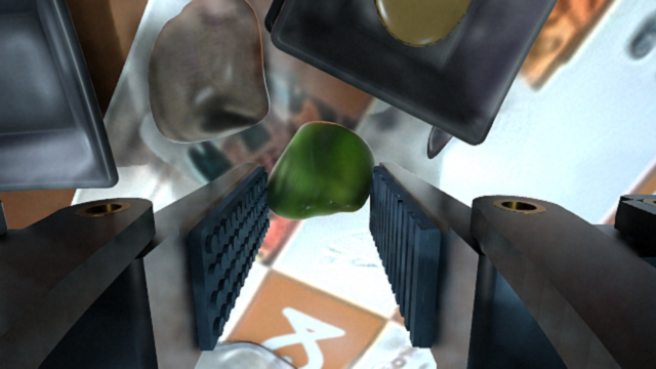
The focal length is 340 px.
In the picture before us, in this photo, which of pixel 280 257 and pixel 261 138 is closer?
pixel 261 138

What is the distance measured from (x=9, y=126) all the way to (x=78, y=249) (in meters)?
0.117

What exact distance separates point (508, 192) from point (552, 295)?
0.473 feet

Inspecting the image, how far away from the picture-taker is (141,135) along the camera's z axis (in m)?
0.125

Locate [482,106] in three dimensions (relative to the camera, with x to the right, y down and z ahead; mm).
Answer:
(45, -23, 99)

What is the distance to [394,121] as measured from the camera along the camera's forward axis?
0.442 ft

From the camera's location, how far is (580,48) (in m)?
0.133

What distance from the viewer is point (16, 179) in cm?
10.4

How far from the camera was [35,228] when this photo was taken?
36mm

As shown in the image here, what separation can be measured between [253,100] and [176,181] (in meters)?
0.046

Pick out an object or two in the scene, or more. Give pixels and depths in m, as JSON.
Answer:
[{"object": "greyish-beige food scrap", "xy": [183, 80], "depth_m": 0.112}, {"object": "green food", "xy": [324, 179], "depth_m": 0.098}]

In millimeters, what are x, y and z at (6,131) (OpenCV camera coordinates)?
(-106, -17, 111)

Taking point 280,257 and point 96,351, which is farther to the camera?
point 280,257

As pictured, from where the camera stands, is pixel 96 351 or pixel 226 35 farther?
pixel 226 35

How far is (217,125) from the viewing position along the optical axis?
121 mm

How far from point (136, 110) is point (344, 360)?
151 millimetres

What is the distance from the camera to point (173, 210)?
0.060m

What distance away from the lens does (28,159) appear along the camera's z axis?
107mm
